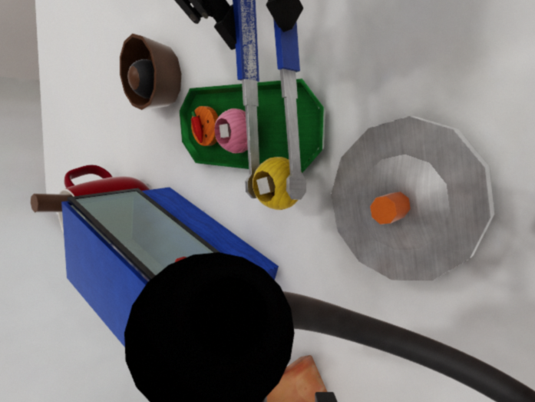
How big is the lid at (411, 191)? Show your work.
Physical span ≈ 10.1 cm
Endpoints: (403, 117), (421, 280)
Apparent span = √((421 - 403)² + (280 - 117)²) = 164 px
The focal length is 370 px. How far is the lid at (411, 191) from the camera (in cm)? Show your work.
Distance from the camera = focal length × physical span / apparent span = 370 × 10.1 / 164 = 22.8 cm
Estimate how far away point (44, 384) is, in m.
0.441
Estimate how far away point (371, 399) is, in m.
0.314
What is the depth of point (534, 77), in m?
0.191
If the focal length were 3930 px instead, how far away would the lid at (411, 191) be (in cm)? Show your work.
Distance from the camera = focal length × physical span / apparent span = 3930 × 10.1 / 164 = 242.0 cm
